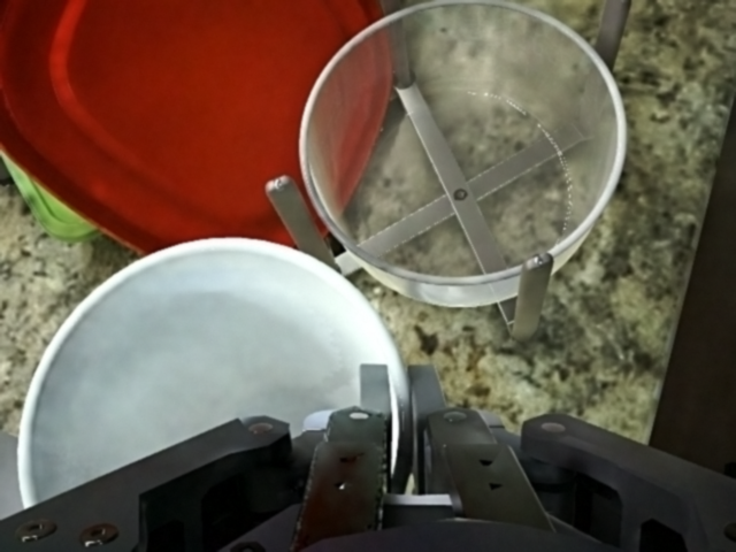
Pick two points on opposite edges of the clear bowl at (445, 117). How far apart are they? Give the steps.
Real size ≈ 12.2 cm
Edges: (351, 256), (576, 32)
Size in pixels = √((576 - 351)² + (256 - 32)²) = 317 px
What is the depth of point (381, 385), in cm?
18.3
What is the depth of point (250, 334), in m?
0.25
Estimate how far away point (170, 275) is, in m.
0.21
